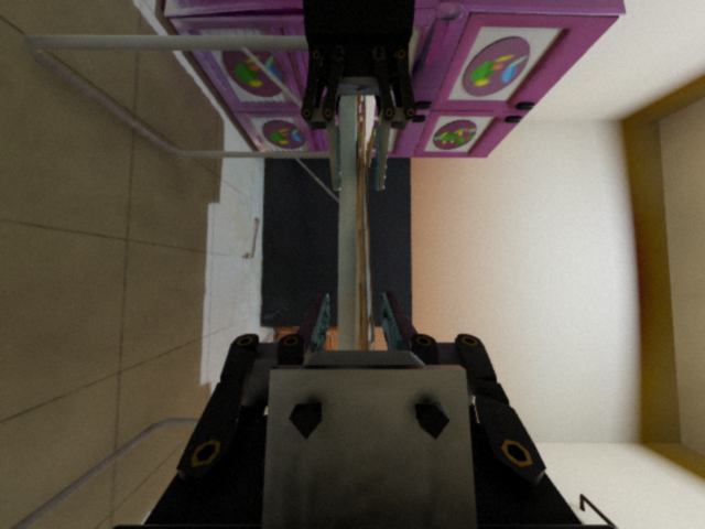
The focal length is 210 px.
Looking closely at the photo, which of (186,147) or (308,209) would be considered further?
(308,209)

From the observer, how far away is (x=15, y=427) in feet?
1.470

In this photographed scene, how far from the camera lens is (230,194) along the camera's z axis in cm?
123.1

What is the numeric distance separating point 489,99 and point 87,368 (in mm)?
1880

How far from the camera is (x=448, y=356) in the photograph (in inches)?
3.60

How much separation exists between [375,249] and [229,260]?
3.224 ft

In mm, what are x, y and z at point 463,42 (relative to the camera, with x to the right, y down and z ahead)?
(433, -869, 840)

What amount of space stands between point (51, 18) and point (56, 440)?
988 mm

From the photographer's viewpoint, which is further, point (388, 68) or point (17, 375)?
point (17, 375)

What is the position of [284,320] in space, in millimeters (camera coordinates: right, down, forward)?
(-514, 422, 1629)

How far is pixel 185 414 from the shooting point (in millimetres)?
904

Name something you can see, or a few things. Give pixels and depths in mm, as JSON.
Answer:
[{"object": "flattened light blue shoe box", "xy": [360, 333], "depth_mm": 166}, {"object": "purple cabinet door", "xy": [491, 129], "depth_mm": 1283}]

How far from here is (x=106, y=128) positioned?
609mm

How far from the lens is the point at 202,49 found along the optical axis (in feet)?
1.446

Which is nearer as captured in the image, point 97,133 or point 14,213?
point 14,213

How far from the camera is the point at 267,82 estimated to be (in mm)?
993

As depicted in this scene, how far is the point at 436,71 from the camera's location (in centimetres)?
94.4

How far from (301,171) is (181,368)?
1452mm
